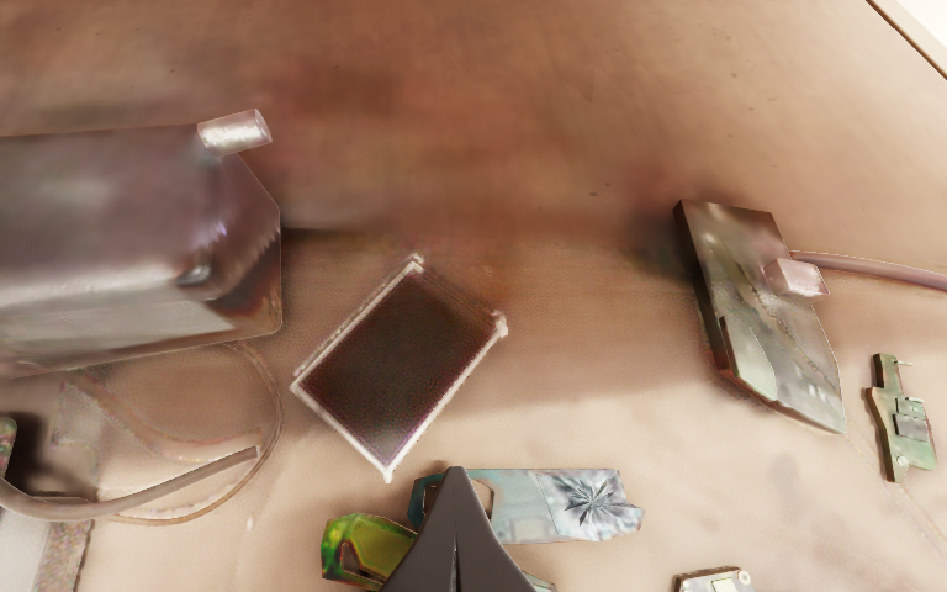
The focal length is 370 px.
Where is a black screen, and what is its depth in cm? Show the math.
Pixel: (376, 392)
Endpoints: (340, 434), (469, 300)
Size in the image = sqrt((469 - 340)^2 + (434 - 300)^2) = 186 px
Actual size ≈ 5.8 cm
Depth = focal length * actual size / size in the image = 370 * 5.8 / 186 = 11.5 cm
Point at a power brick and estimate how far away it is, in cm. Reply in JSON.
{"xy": [190, 213], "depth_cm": 9.6}
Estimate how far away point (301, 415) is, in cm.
11.6
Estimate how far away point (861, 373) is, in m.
0.12
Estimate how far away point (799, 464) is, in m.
0.11
